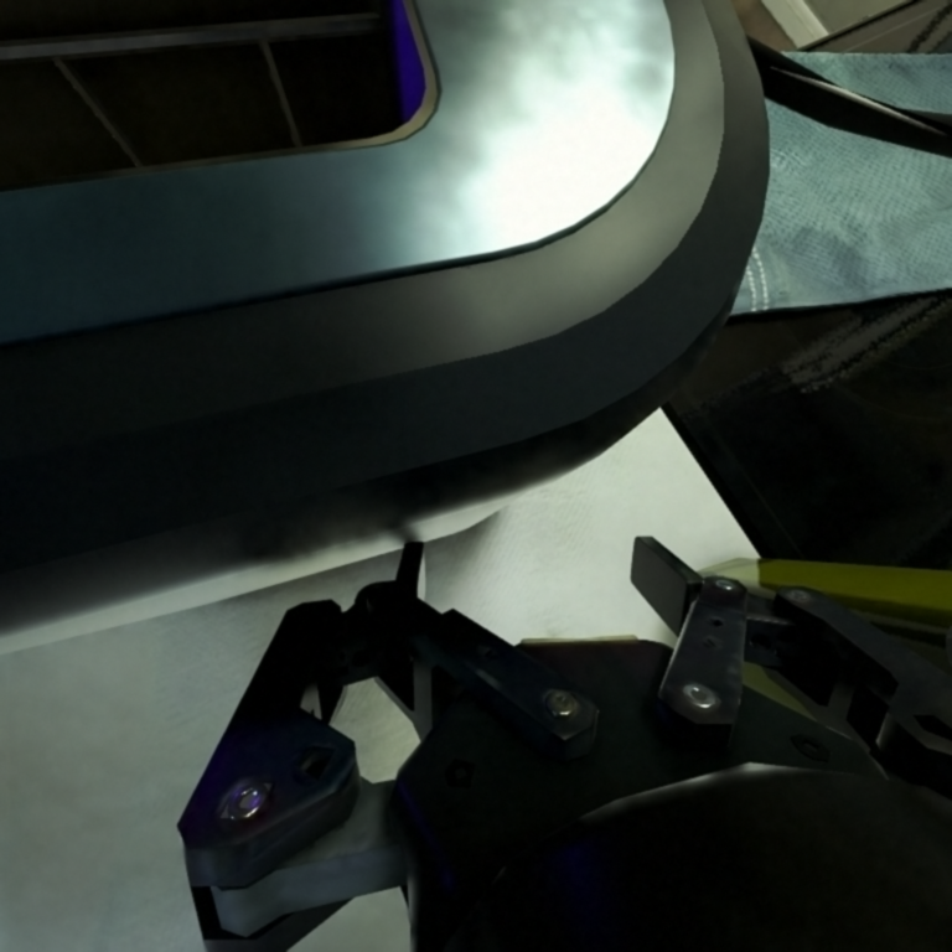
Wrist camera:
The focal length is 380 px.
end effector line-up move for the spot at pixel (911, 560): 272 millimetres to the right, 44 millimetres down.
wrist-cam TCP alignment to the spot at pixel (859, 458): 248 millimetres to the right, 21 millimetres up.
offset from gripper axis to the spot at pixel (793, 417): 203 millimetres to the right, 48 millimetres up.
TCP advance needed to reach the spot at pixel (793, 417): 94 millimetres.
